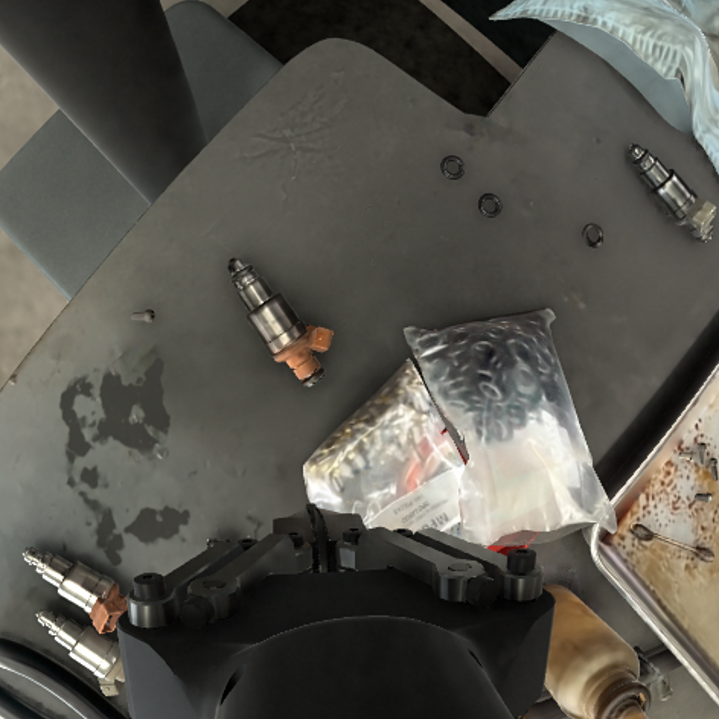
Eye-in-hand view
Please say distance from gripper finger tip until the fuel injector at pixel (89, 597). Report lengths in mm.
Answer:
The fuel injector at pixel (89, 597) is located 156 millimetres from the end effector's fingertips.
What move in the plane at right angles to the fingers makes the tool tip face the black handled pliers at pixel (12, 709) head-on, in mm?
Answer:
In its own frame, the gripper should go toward the black handled pliers by 181 millimetres to the left and 164 millimetres down.
